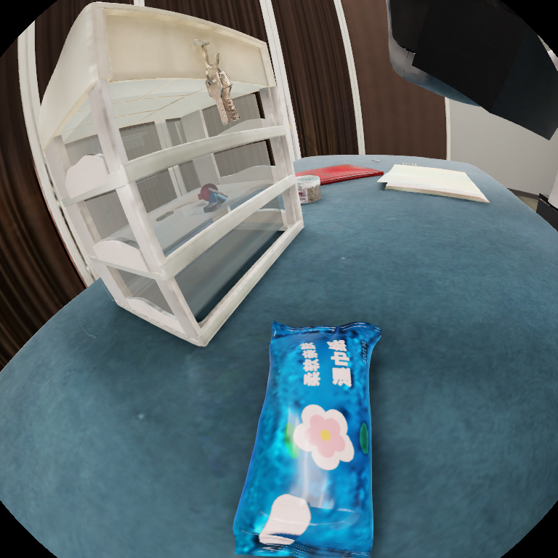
The additional distance from the camera to the red certificate booklet at (343, 175), beyond the keys at (223, 85), is 368mm.
The real-world distance between the red certificate booklet at (343, 175) and the blue wet wipes pack at (316, 419) is approximately 524mm.
Seen from the camera, the organizer at (145, 200) lies at a depth of 135mm.
The depth of the point at (443, 311) is 155mm.
Comparing how far the point at (500, 421) and the point at (25, 391) are from the camera, the farther is the point at (25, 391).
